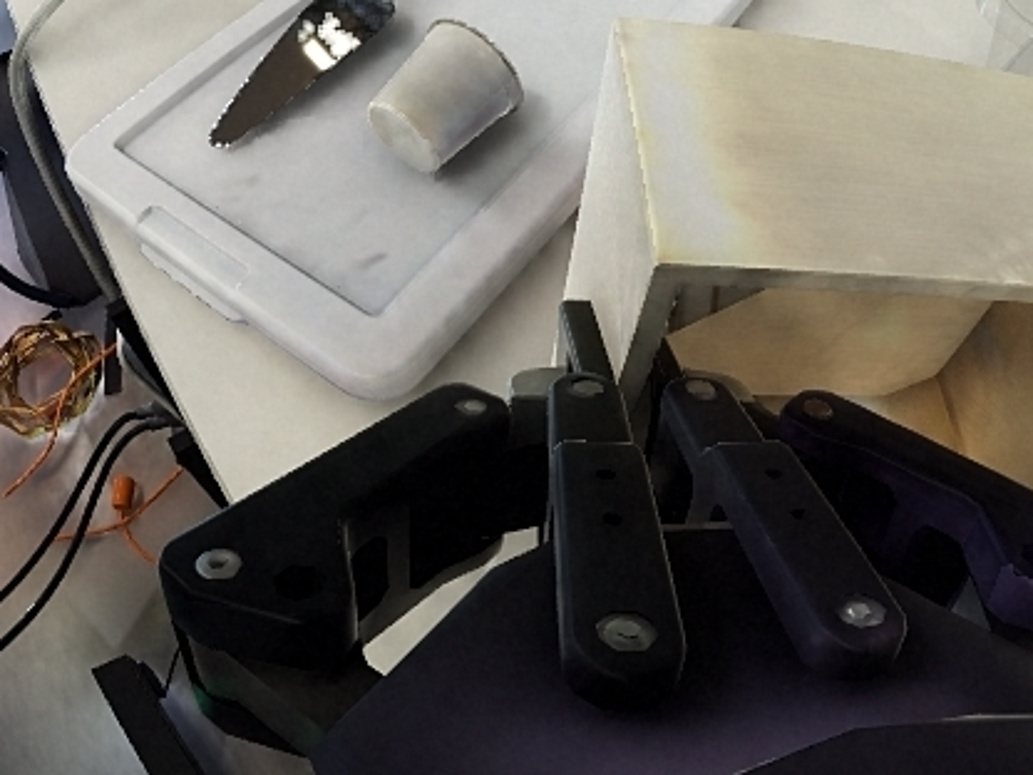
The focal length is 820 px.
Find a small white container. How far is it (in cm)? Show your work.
Position in the image: (443, 113)
Opposite edges: (392, 149), (496, 44)
Apparent span = √((496 - 392)² + (149 - 44)²) = 148 px
Real span ≈ 5.7 cm
Depth = focal length × real span / apparent span = 820 × 5.7 / 148 = 31.6 cm
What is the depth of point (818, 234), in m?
0.115
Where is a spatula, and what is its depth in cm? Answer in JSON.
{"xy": [316, 53], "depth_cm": 34.8}
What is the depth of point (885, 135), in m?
0.132
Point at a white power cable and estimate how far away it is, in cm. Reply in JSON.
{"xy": [23, 45], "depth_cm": 38.7}
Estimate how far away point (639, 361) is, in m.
0.129
